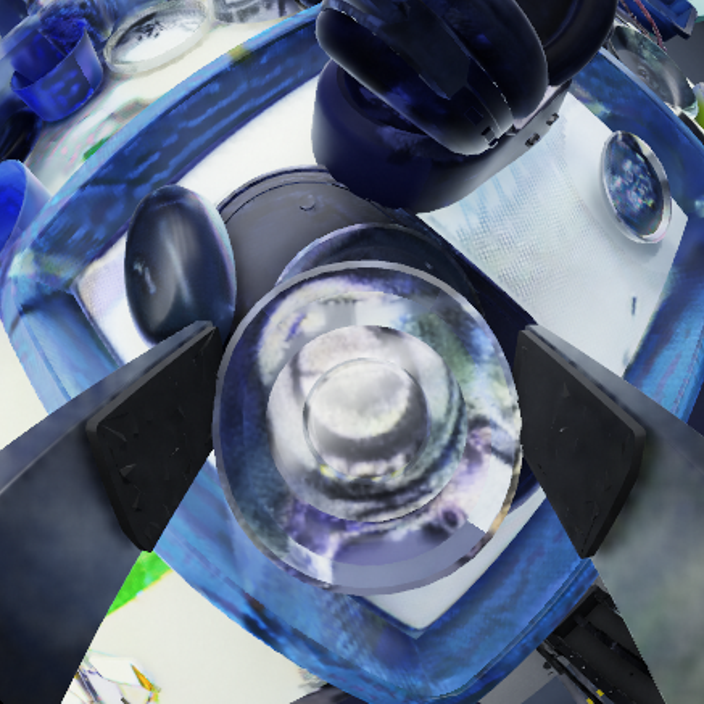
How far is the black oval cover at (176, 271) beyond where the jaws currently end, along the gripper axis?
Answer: About 4.3 centimeters
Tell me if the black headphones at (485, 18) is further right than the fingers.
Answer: Yes
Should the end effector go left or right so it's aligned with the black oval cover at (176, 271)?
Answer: Left
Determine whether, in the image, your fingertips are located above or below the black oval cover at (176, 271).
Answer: Below
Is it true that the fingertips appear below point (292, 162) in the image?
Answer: Yes
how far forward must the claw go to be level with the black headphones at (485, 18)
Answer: About 1.1 centimeters
